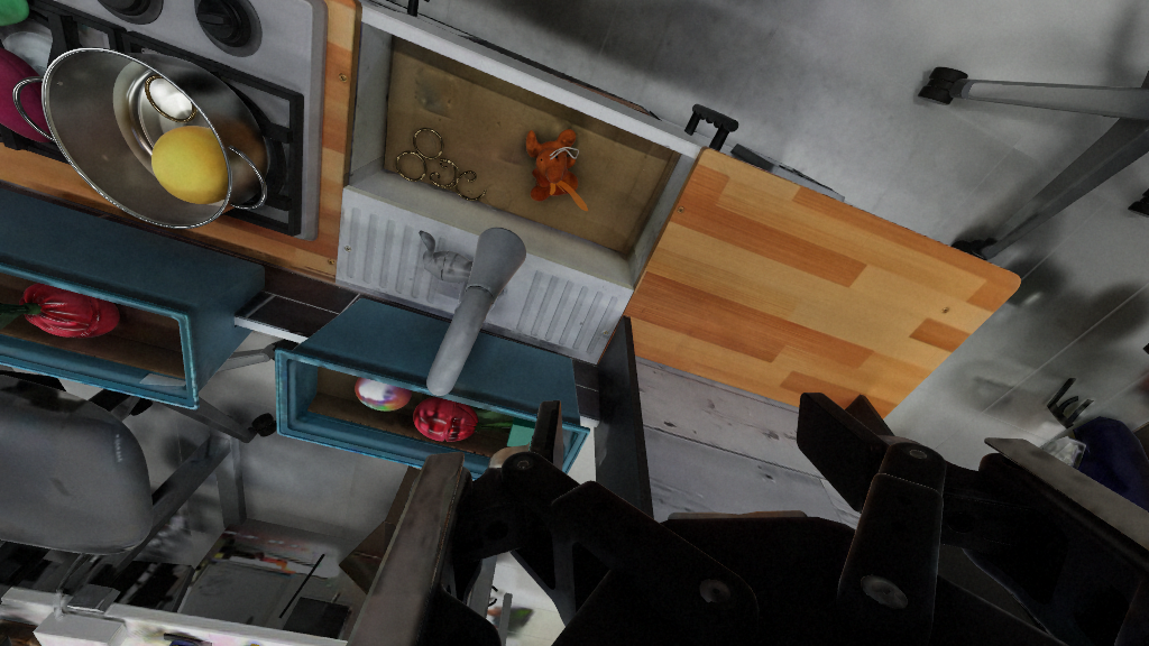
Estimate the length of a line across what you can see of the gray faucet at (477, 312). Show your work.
Actual span ~ 12.3 cm
Edges: (449, 392), (508, 230)
Span in the image = sqrt((508 - 449)**2 + (392 - 230)**2) = 172 px
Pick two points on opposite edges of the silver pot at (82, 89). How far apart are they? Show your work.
Actual span ~ 13.5 cm
Edges: (94, 189), (210, 72)
Span in the image = sqrt((210 - 94)**2 + (189 - 72)**2) = 165 px
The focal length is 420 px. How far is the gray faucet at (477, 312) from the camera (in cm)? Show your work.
Depth = focal length * actual span / span in the image = 420 * 12.3 / 172 = 30.0 cm
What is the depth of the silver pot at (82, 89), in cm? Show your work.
Depth = focal length * actual span / span in the image = 420 * 13.5 / 165 = 34.4 cm
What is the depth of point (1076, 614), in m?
0.083
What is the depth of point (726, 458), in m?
0.438
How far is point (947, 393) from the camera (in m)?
1.293
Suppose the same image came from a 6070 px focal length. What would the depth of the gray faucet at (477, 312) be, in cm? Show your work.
Depth = focal length * actual span / span in the image = 6070 * 12.3 / 172 = 434.1 cm
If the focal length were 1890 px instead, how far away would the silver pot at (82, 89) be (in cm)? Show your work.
Depth = focal length * actual span / span in the image = 1890 * 13.5 / 165 = 154.6 cm
